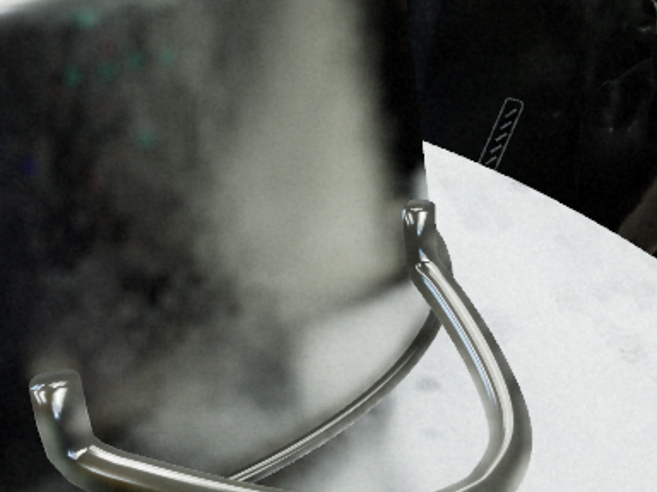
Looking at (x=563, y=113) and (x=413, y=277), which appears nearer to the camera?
(x=413, y=277)

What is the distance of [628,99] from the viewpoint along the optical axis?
2.446 feet

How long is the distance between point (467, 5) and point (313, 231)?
25.57 inches

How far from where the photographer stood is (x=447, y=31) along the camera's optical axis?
2.410 feet

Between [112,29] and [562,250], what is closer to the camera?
[112,29]

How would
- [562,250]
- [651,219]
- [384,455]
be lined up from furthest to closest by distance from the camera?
[651,219]
[562,250]
[384,455]

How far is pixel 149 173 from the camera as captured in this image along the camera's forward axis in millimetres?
100

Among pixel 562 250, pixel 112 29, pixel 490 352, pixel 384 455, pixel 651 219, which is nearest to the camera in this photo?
pixel 112 29

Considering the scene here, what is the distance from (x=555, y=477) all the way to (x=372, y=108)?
66 millimetres

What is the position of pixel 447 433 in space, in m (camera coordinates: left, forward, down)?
(-0.019, 0.159, 0.029)

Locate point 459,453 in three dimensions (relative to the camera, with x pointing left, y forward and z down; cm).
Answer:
(-2.0, 15.6, 3.2)

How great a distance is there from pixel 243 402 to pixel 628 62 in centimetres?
80.1

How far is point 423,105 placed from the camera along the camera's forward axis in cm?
73.7

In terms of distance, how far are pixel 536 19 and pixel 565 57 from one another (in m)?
0.044

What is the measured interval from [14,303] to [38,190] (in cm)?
1.1

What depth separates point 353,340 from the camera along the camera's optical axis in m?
0.124

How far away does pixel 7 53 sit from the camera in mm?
92

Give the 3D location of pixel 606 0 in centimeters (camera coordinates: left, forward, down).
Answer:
(-21.8, 79.2, -19.3)

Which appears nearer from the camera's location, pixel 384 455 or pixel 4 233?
pixel 4 233

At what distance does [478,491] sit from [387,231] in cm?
3.9

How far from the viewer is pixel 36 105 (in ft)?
0.308

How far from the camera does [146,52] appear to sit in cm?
9.7

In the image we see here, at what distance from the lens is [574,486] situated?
150mm
